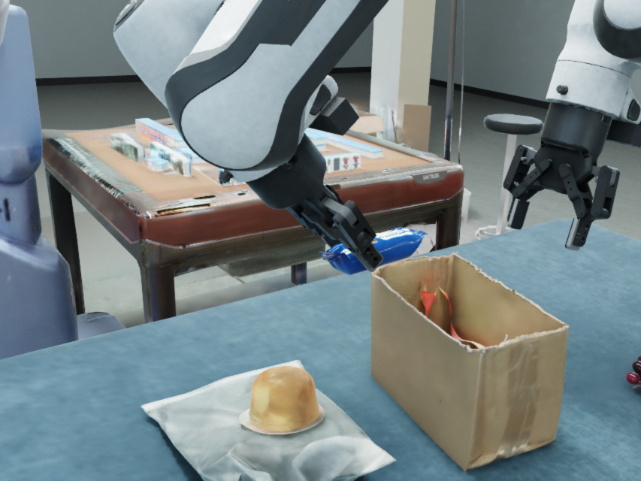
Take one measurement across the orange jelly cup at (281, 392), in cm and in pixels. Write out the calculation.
Real span ~ 7.5 cm
Endpoints: (281, 366), (281, 433)
Span in pixels = 433 - 366 = 67 px
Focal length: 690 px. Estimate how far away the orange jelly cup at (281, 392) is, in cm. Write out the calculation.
Distance from the camera = focal length * real span / span in pixels = 690 * 7.5 / 67 = 77.2 cm
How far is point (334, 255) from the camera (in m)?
0.73
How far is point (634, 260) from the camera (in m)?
1.40
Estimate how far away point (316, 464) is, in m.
0.68
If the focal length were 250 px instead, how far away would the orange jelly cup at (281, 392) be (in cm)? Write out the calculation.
Distance from the camera = focal length * real span / span in pixels = 250 * 7.5 / 67 = 28.0 cm
